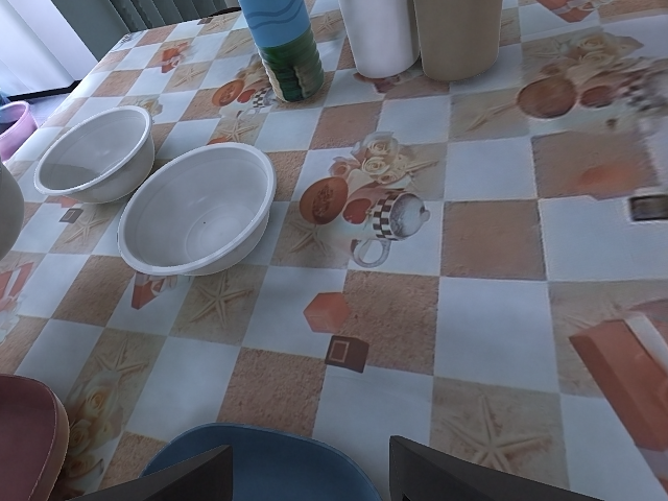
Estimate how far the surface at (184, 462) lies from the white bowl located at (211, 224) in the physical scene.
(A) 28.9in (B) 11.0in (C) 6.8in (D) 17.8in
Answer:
(B)
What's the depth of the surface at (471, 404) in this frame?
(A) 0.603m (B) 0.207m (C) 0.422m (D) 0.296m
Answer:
(B)
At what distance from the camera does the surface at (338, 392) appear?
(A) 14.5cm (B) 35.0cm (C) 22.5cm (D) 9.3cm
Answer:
(C)
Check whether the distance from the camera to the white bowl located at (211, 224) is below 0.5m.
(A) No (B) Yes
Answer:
(B)
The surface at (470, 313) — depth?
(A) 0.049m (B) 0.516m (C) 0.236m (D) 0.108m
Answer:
(C)
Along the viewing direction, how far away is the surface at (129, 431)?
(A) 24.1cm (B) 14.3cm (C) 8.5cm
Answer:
(A)
